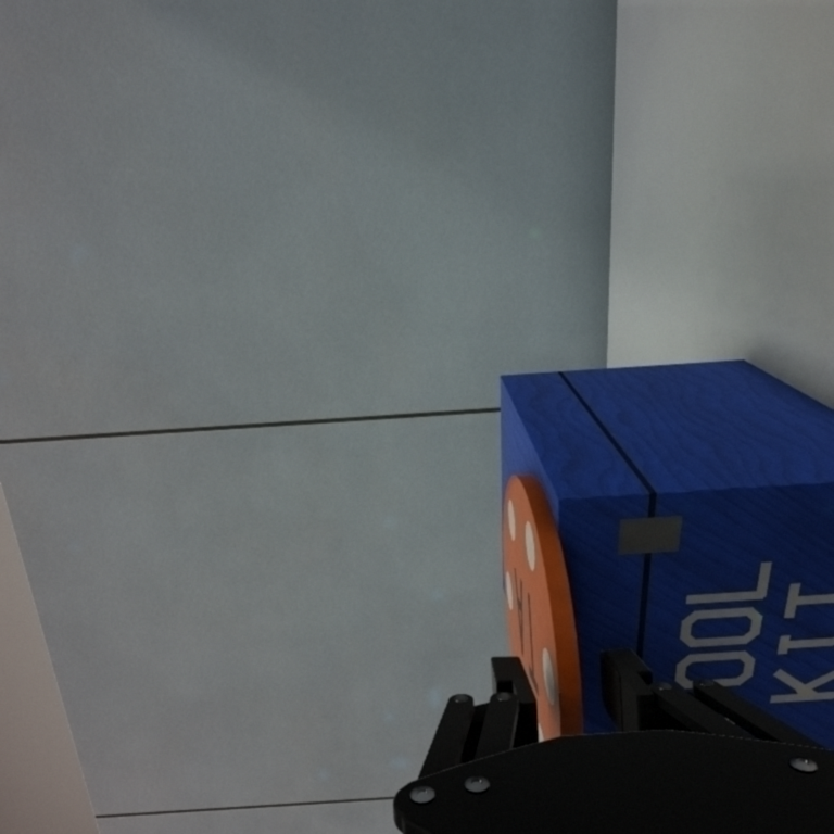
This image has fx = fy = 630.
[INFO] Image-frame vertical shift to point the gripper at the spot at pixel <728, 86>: up
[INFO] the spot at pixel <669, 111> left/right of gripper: right
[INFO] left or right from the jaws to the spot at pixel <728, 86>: right
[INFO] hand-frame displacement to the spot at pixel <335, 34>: 3.8 in to the left; 12.8 in up; 10.2 in forward
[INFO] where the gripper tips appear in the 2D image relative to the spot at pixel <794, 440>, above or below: below
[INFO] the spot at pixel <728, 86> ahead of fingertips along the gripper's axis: 4.5 in
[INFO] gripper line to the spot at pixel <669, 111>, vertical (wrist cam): 9.4 in up
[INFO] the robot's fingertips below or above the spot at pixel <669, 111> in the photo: below
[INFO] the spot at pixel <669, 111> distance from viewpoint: 13.9 in
